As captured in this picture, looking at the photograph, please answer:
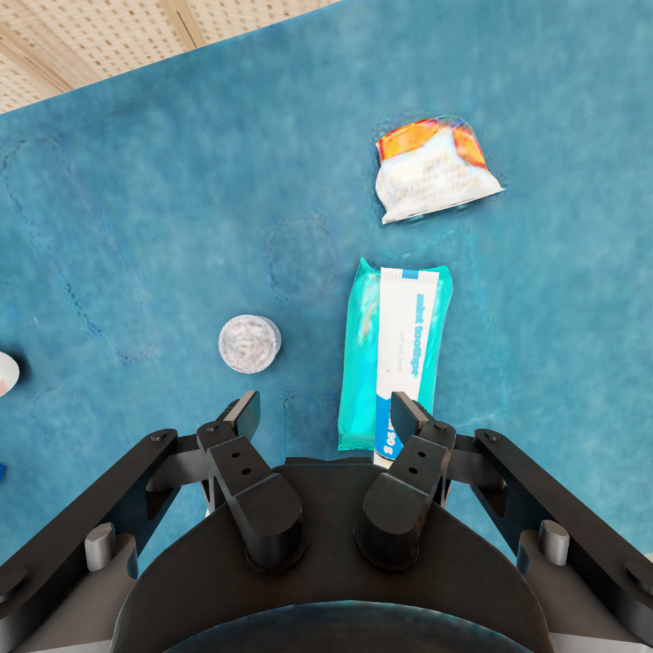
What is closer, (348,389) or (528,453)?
(348,389)

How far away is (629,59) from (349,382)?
1.403 ft

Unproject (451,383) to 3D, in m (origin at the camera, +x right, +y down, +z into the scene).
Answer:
(0.146, 0.066, 0.261)

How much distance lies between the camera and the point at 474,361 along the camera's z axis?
0.26 m

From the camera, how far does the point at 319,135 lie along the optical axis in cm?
23.7

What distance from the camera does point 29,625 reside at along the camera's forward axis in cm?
4.1

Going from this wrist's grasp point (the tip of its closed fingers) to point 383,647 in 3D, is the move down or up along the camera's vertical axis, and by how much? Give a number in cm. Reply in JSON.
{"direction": "up", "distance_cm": 2.1}

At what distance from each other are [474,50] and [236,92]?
246mm

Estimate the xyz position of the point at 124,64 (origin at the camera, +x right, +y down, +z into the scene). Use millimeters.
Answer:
(-653, -847, 726)

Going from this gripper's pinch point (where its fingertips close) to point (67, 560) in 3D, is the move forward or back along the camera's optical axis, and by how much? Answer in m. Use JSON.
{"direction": "back", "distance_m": 0.100}

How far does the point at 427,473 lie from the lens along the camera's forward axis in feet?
0.22

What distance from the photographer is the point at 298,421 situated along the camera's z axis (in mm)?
270

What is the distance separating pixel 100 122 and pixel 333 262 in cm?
29.1

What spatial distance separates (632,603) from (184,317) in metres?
0.32

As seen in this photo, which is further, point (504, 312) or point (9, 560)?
point (504, 312)

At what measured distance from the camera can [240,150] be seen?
241 mm

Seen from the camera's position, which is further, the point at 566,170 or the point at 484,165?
the point at 566,170

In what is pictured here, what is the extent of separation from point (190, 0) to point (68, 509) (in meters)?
1.13

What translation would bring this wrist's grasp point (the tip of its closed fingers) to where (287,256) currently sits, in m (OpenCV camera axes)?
(-0.043, -0.128, 0.103)

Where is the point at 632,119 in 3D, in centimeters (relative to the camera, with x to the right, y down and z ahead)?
(31.3, -21.2, 22.9)

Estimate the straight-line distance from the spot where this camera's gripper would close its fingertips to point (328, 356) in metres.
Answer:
0.11

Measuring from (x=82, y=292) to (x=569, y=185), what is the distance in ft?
1.81

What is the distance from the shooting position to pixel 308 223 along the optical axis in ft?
0.81

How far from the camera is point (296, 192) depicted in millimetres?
244

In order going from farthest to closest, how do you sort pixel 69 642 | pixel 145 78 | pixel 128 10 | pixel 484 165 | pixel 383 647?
pixel 128 10, pixel 145 78, pixel 484 165, pixel 69 642, pixel 383 647

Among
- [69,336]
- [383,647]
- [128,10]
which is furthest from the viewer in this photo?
[128,10]

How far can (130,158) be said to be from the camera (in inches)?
9.60
